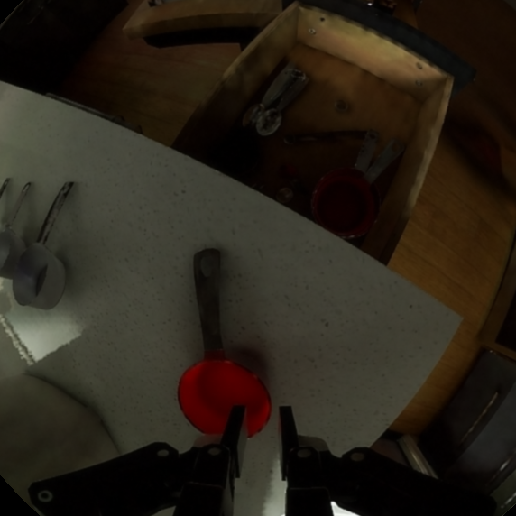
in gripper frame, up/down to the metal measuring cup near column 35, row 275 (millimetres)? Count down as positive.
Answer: -70
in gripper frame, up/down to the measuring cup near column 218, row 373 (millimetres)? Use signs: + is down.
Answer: -3
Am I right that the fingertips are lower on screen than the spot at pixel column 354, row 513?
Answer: No
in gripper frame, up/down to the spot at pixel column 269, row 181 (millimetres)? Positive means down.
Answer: -205
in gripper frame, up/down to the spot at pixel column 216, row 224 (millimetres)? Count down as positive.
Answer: -115
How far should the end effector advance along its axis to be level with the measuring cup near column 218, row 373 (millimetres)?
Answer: 57
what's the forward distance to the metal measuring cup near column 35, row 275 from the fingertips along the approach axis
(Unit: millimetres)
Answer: 52
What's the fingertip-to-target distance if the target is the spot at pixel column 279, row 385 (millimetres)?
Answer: 62
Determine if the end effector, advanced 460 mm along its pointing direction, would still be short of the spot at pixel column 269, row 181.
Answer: No
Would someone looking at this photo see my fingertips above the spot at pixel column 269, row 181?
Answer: No
